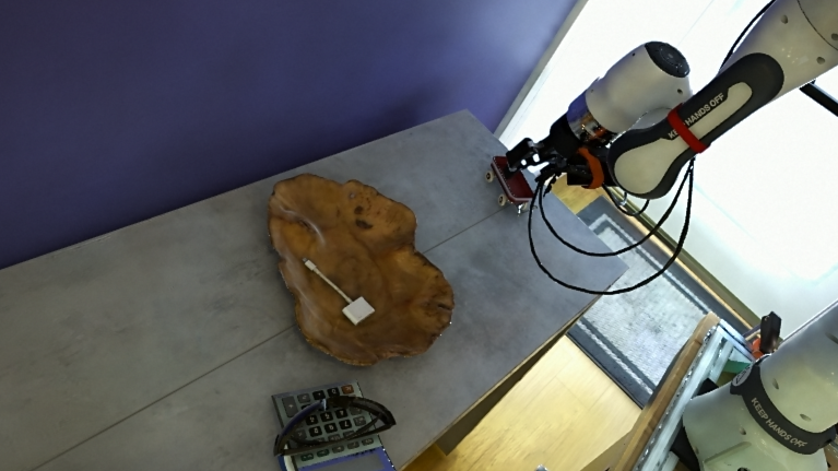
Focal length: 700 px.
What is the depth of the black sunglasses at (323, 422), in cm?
74.5
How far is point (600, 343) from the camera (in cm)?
224.4
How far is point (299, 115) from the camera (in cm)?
101.0
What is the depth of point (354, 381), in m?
0.82
